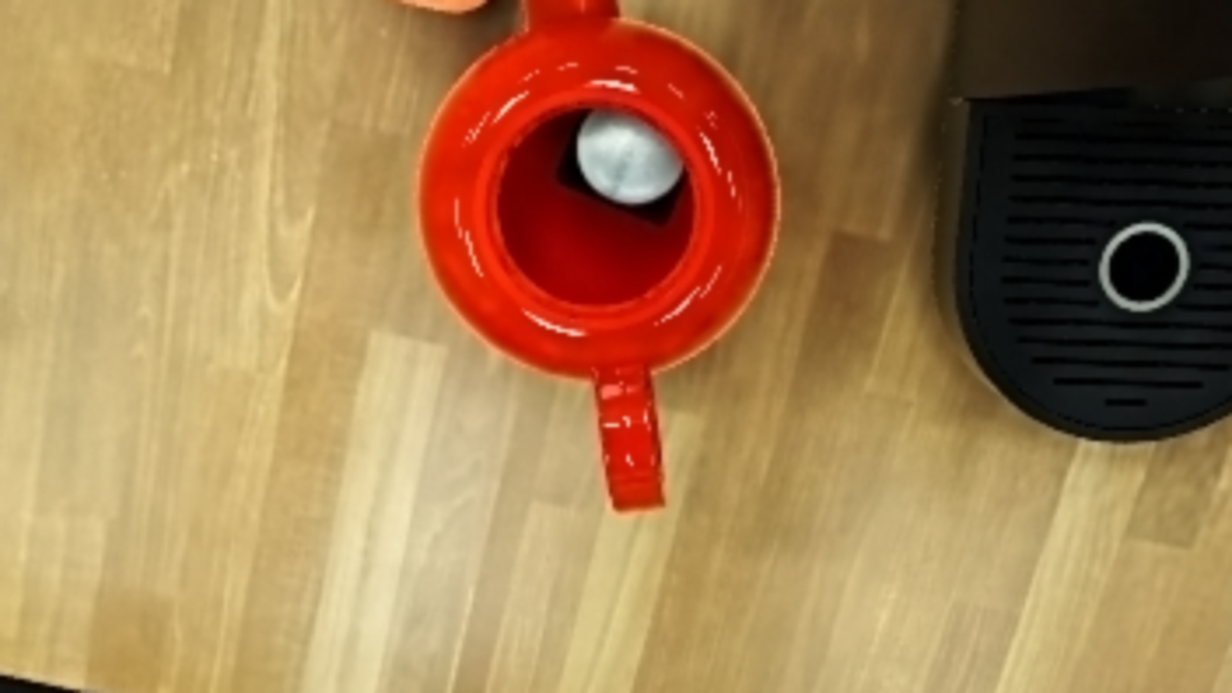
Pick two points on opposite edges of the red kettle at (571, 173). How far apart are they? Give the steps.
Real size: about 9.4 cm
Edges: (430, 267), (726, 70)
Size in the image = sqrt((726 - 430)^2 + (267 - 70)^2) = 356 px
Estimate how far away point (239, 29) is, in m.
0.323
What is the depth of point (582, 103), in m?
0.254
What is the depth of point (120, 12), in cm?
32.2
